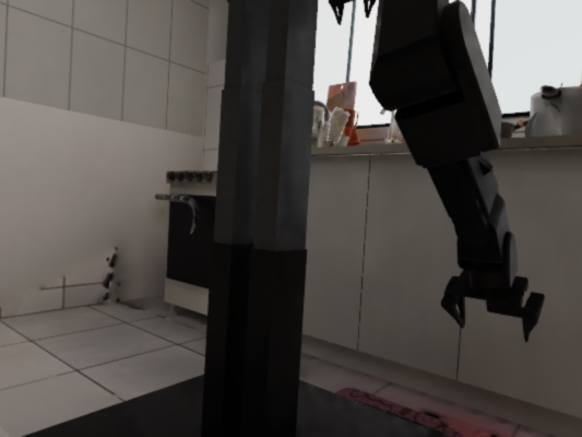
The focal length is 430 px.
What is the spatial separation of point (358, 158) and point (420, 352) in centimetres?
74.7

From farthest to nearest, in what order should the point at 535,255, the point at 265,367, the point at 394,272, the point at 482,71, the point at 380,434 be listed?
the point at 394,272 > the point at 535,255 > the point at 380,434 > the point at 265,367 > the point at 482,71

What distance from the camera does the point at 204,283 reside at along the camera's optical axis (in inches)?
87.84

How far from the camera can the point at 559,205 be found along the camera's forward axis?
4.056 ft

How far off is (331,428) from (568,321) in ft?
2.715

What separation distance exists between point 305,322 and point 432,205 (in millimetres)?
739

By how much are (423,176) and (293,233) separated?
3.155ft

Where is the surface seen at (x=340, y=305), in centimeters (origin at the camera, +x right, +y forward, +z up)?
(19.6, 171.6, -34.8)

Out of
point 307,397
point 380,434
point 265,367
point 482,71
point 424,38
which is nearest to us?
point 424,38

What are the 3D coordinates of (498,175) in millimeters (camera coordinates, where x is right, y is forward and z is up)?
(652, 1344, 135)

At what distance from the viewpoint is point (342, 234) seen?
1715 mm

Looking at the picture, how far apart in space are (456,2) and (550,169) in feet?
3.293

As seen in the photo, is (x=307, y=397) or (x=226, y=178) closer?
(x=226, y=178)

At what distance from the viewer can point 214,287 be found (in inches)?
28.53

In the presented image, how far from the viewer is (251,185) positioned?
730 mm

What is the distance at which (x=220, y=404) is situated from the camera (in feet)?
2.336

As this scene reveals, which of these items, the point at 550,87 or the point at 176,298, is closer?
the point at 550,87

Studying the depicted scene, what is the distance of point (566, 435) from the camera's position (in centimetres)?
126.8

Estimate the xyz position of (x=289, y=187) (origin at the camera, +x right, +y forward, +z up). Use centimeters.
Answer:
(-0.2, 66.1, 4.8)

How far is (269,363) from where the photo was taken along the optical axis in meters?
0.647

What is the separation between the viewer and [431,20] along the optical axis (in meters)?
0.439

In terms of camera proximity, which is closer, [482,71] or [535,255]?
[482,71]

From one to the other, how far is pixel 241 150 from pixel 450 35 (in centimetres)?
37.2
